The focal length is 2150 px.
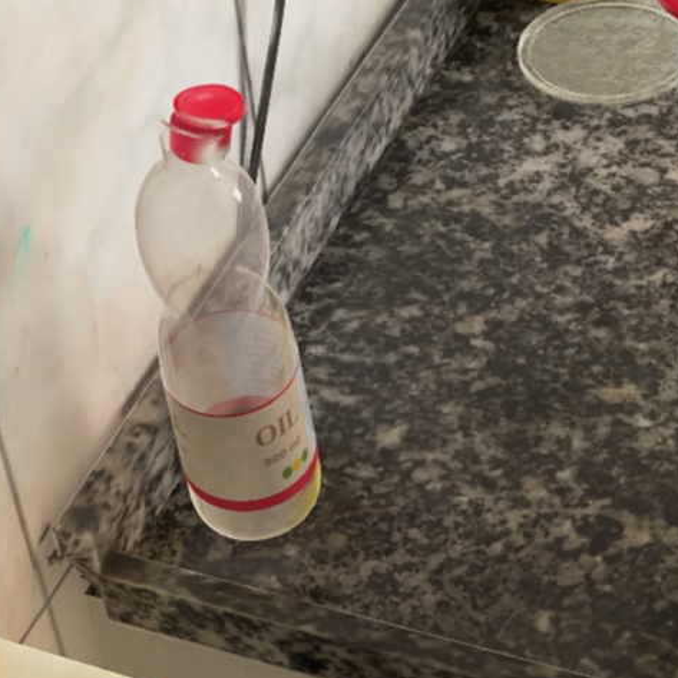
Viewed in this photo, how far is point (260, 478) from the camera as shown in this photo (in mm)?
1212

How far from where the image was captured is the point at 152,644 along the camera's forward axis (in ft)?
4.240

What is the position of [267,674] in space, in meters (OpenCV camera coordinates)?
(-0.042, 0.198, 1.265)

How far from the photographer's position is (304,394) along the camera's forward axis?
1.218 meters

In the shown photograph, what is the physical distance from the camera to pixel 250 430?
118.6cm

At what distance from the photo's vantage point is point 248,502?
4.012 ft

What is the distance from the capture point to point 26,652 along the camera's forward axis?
1.135 metres

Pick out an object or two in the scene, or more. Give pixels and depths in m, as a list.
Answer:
- oil bottle (202, 353): 1.156 m
- clear round plastic lid (571, 52): 1.582 m

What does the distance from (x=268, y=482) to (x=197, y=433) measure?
0.054 m

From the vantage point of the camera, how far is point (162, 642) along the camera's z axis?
1287 mm

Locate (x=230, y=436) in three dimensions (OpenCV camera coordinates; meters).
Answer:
(-0.060, 0.054, 1.186)

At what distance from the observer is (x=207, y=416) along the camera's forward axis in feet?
3.866
